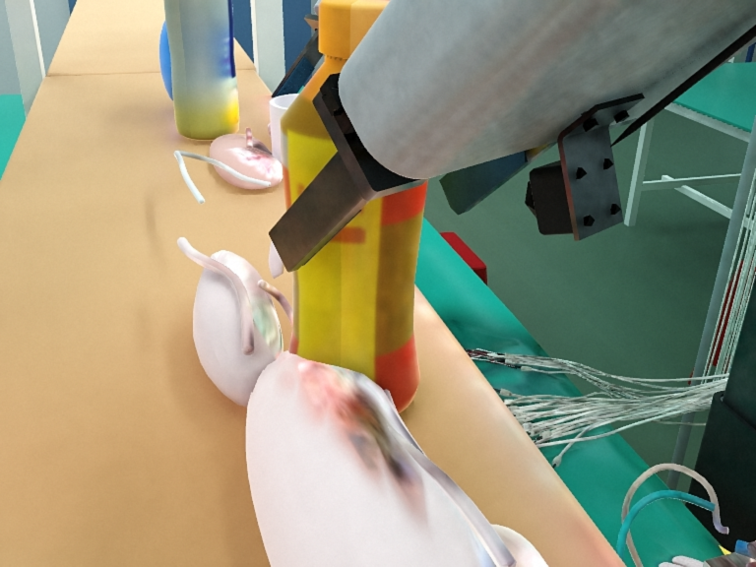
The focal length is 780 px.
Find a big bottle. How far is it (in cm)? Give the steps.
Position in the image: (195, 41)
Opposite edges: (171, 71), (235, 67)
Apparent size = √((235 - 171)² + (71 - 67)²) = 64 px
True size ≈ 6.6 cm
Depth = focal length × true size / apparent size = 780 × 6.6 / 64 = 80.4 cm
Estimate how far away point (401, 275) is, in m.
0.36
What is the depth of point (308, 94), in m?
0.34
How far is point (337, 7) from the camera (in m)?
0.32
